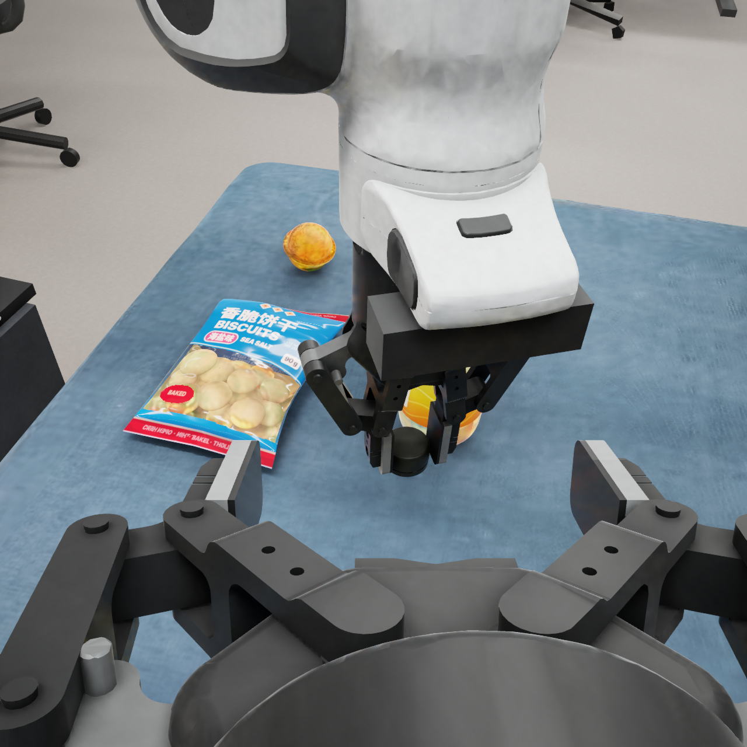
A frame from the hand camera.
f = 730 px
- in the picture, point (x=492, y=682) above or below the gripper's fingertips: below
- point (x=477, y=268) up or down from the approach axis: up
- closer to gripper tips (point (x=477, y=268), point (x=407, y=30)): point (x=477, y=268)
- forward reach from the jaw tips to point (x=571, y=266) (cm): 9.0
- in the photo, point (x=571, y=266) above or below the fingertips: above
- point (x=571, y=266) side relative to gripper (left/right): right
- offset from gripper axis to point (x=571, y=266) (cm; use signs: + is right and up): [6.4, 4.1]
